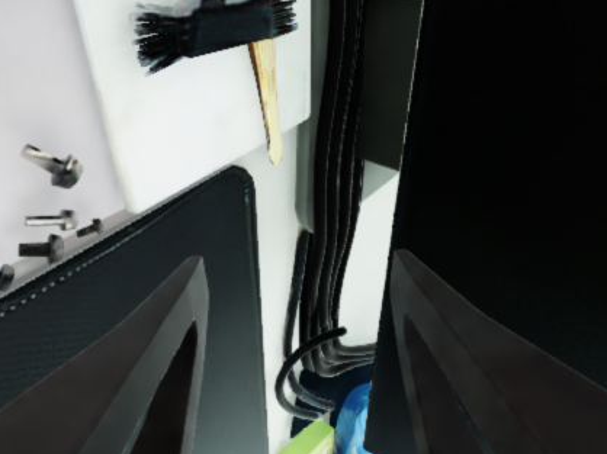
Which is closer to where the photo was taken from, the gold tweezers at column 263, row 74 or the small black brush at column 188, row 23?
the small black brush
Which is closer to where the photo was taken from, the small screw at column 66, row 168 or the black cable at column 301, row 232?
the small screw
Which is closer to where the photo was taken from, the point at column 279, row 41 or the point at column 506, row 48?
the point at column 506, row 48
Which is closer to where the photo was taken from, the point at column 446, row 264 or the point at column 558, row 2?
the point at column 558, row 2
